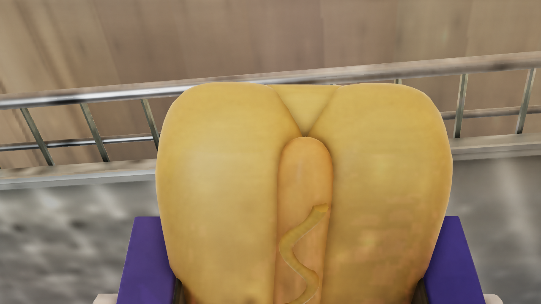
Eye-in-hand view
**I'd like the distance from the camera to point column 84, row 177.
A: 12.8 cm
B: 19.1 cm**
B

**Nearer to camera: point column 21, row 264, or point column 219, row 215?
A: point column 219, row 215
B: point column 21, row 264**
A

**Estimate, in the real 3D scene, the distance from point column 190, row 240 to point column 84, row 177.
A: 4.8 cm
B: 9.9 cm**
B

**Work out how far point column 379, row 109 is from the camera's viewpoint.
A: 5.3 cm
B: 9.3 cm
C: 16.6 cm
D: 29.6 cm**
B

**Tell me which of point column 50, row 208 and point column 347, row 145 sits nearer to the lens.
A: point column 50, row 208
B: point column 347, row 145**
B

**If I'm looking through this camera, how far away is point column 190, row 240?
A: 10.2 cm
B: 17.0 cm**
A

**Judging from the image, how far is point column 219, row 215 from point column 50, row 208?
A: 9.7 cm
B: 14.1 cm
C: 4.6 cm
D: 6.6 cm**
B

